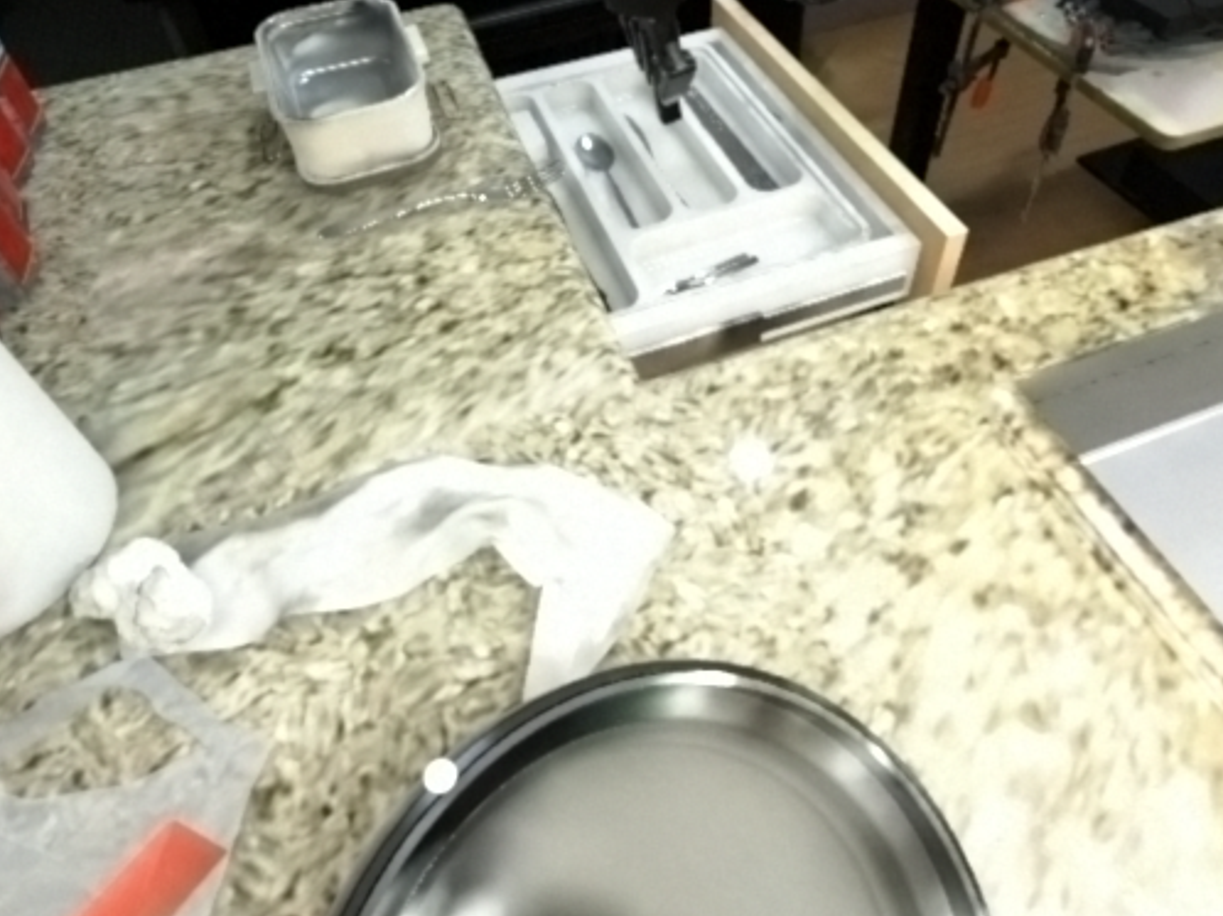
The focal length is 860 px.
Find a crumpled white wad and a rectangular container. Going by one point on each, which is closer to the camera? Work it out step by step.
Crumpled white wad: at (136, 583), depth ≈ 43.5 cm
Rectangular container: at (327, 77), depth ≈ 79.7 cm
Depths: 43.5 < 79.7
Answer: crumpled white wad
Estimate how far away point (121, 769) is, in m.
0.406
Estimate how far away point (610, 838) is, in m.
0.306
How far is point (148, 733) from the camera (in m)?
0.417
